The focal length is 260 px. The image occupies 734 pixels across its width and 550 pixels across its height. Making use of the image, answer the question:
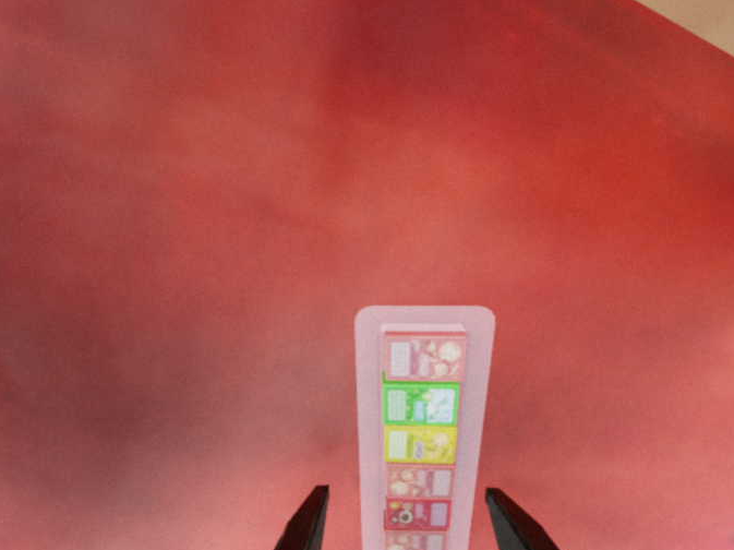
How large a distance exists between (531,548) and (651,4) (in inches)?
10.88

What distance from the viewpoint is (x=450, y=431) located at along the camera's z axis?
89 mm

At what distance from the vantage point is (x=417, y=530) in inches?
4.16

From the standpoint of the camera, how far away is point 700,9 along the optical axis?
0.357ft

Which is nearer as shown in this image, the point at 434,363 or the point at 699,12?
the point at 434,363

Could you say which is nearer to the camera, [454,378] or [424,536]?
[454,378]

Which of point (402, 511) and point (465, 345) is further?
point (402, 511)

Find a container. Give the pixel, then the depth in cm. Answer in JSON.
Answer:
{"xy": [441, 369], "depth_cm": 8.2}

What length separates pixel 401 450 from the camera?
9.3 centimetres

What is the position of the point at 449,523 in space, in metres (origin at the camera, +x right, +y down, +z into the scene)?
(0.034, 0.093, 0.103)

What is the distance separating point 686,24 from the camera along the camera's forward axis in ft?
0.37

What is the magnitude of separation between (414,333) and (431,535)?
88 millimetres

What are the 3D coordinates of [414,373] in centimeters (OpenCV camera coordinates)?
(1.7, 2.9, 8.3)

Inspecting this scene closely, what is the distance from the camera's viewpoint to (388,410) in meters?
0.09

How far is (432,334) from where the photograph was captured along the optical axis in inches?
3.15

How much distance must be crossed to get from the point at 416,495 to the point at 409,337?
0.07 metres

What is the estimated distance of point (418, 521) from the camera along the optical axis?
10.4 cm
